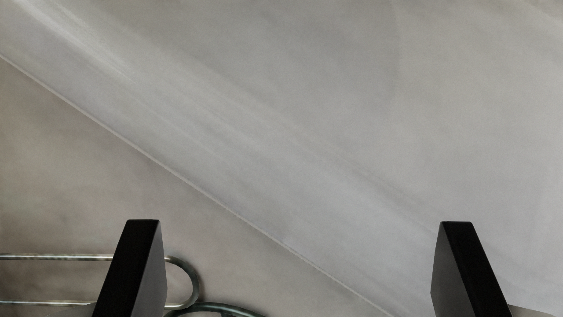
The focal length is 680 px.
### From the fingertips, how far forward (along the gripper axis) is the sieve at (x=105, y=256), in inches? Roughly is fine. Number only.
6

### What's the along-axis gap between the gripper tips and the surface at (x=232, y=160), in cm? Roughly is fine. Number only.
11

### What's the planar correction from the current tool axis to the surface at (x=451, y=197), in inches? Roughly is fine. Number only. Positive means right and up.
[3, -2]

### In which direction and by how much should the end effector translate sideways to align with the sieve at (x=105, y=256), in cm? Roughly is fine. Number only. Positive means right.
-9

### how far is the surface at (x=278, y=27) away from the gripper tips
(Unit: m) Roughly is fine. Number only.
0.17

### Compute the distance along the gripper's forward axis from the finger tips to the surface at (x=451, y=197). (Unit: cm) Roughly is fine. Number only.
11

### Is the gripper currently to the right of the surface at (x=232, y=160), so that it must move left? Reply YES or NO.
YES

